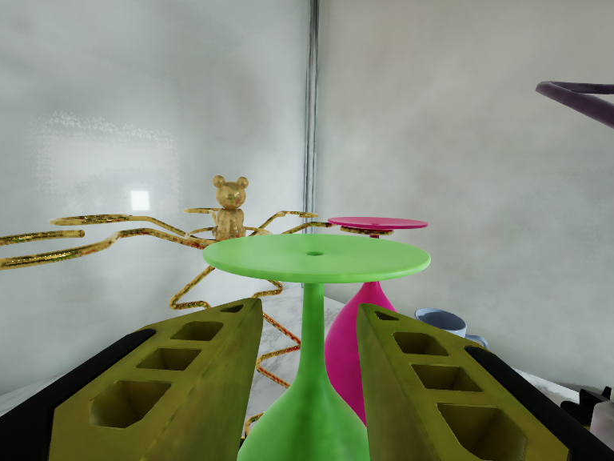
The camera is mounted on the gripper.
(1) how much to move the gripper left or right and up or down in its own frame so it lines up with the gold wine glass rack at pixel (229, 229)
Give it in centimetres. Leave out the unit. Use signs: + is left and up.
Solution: [+6.6, -1.3]
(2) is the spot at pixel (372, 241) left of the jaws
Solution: nope
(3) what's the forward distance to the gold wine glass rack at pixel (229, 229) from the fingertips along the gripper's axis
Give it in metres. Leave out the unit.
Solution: 0.090
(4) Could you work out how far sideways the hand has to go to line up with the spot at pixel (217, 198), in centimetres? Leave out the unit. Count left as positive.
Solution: +7.4
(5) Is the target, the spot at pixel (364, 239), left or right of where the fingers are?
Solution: right
